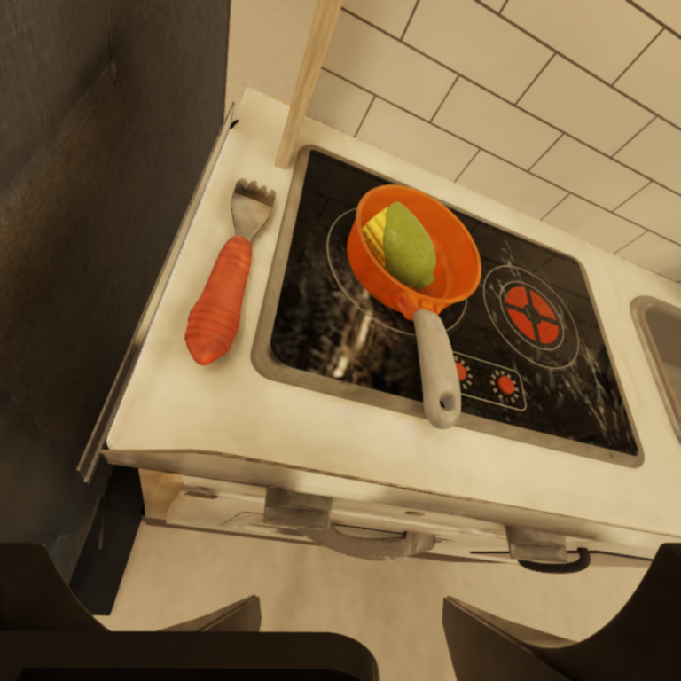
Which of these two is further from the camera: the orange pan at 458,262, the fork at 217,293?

the orange pan

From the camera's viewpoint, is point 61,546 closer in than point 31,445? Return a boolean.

false

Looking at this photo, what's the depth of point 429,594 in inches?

32.9 inches

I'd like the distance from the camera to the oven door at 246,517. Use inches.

13.4 inches

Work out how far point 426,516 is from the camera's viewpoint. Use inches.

11.1 inches

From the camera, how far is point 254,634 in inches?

1.3 inches

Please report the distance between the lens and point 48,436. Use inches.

16.6 inches

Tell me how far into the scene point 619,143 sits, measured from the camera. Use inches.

11.8 inches

